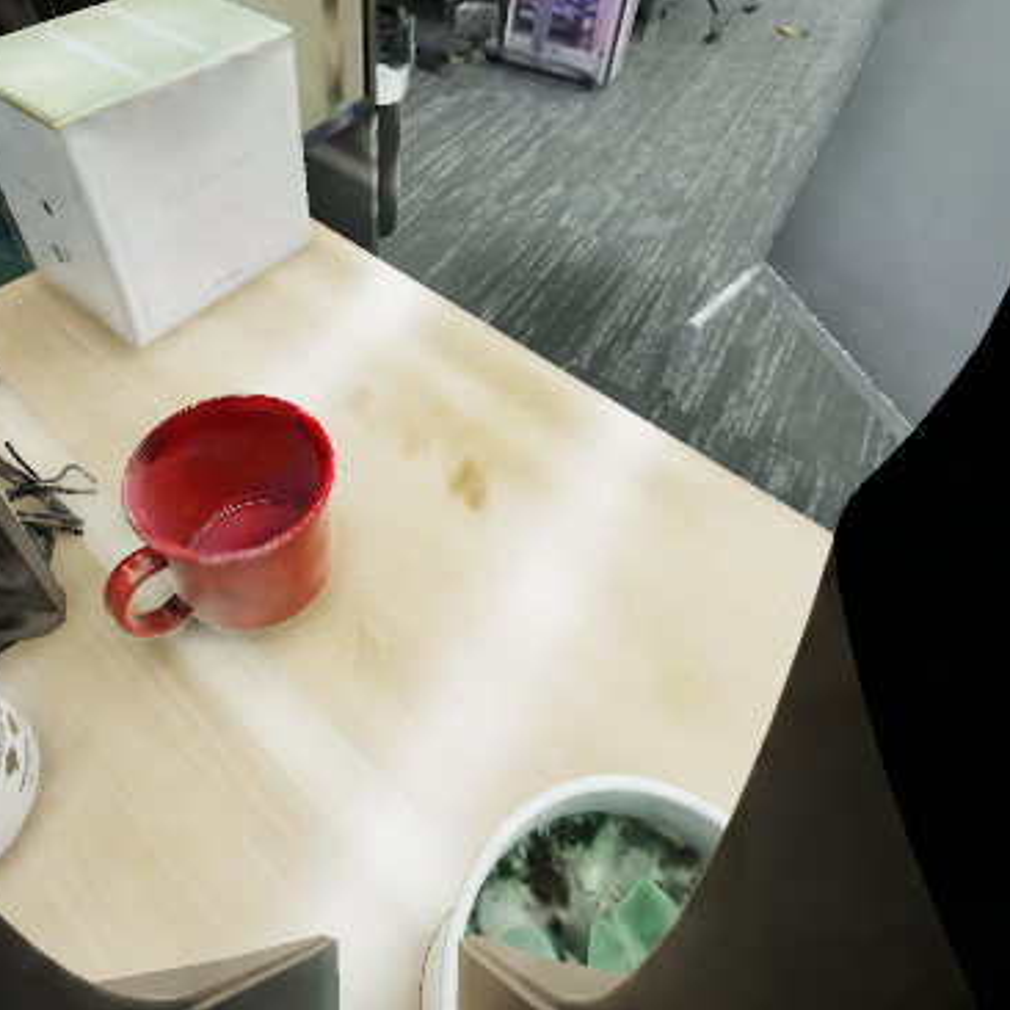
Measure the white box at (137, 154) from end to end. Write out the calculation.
True size ≈ 19.8 cm
Endpoints: (14, 213), (297, 80)
Size in the image = √((297 − 14)² + (213 − 80)²) = 313 px
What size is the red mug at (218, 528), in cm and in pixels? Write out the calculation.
True size ≈ 10.9 cm
Endpoints: (216, 628), (223, 394)
Size in the image = √((223 − 216)² + (628 − 394)²) = 234 px
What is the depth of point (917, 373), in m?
1.39
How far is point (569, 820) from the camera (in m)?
0.17
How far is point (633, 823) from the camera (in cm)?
16.6
